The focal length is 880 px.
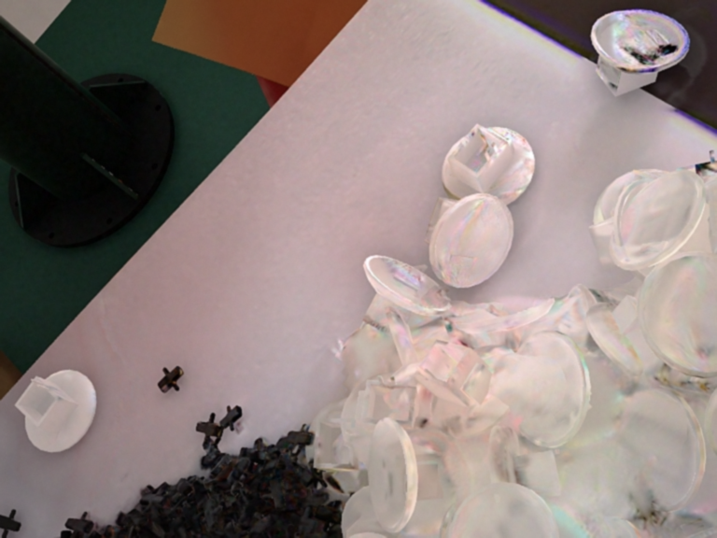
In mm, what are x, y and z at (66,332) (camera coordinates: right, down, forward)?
(-121, 26, 365)

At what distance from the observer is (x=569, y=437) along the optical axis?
238mm

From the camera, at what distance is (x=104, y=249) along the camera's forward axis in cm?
107.6

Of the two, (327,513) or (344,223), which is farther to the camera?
(344,223)

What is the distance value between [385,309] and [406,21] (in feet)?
0.450

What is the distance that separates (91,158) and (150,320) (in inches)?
30.05

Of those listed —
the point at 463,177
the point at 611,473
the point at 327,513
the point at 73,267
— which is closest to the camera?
the point at 611,473

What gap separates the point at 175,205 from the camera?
1.060 meters

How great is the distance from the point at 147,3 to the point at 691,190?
43.44 inches

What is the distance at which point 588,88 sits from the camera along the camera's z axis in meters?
0.320

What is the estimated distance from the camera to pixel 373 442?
0.270 metres

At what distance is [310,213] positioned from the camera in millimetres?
343

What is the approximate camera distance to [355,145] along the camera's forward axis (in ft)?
1.139

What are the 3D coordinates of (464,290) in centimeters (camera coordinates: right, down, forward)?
(3.7, 0.7, 30.6)

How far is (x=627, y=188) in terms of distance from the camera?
260mm

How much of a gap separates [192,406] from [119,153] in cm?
82.5

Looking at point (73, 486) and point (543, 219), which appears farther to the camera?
point (73, 486)
